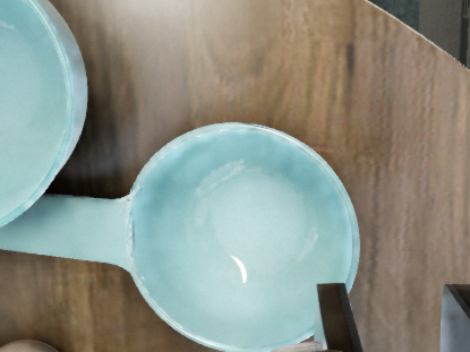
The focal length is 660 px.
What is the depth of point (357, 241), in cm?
21.9
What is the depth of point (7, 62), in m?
0.249
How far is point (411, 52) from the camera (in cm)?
25.6
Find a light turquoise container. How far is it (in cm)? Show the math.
Position in the image: (195, 241)
Endpoints: (151, 308), (240, 122)
Apparent size = √((240 - 151)² + (308 - 122)²) = 206 px
Real size ≈ 7.5 cm
Depth = focal length · real size / apparent size = 660 · 7.5 / 206 = 24.0 cm
